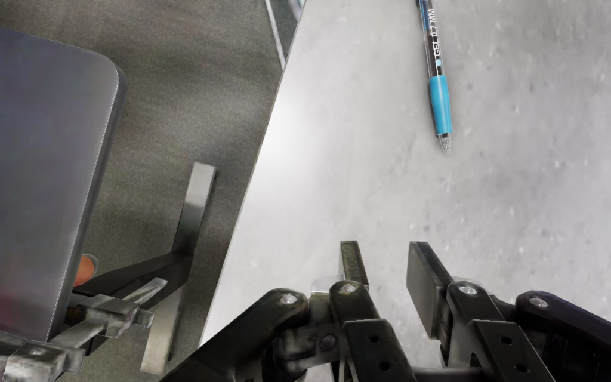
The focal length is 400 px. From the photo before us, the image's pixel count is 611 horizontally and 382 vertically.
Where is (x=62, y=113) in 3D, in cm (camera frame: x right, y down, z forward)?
(-16.7, -5.4, 27.5)

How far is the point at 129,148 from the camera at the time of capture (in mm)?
1227

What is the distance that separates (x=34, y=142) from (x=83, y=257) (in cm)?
18.5

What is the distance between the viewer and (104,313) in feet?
1.03

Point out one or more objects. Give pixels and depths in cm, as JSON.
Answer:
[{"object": "blue pen", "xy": [435, 78], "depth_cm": 27.5}]

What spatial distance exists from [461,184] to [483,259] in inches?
2.18

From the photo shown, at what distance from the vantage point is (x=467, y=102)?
0.29 meters

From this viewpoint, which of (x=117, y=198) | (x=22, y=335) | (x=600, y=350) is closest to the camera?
(x=600, y=350)

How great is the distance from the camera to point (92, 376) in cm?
118.1

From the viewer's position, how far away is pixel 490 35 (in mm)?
292

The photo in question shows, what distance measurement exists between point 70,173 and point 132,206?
101.6 centimetres

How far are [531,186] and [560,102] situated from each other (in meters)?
0.07

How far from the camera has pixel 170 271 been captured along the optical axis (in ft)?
2.97

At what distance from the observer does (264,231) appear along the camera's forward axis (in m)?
0.27

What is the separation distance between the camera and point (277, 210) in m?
0.27

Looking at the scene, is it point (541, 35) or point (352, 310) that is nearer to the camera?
point (352, 310)

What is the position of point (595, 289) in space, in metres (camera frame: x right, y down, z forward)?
(0.208, 0.070, 0.286)

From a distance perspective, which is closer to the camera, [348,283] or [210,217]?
[348,283]
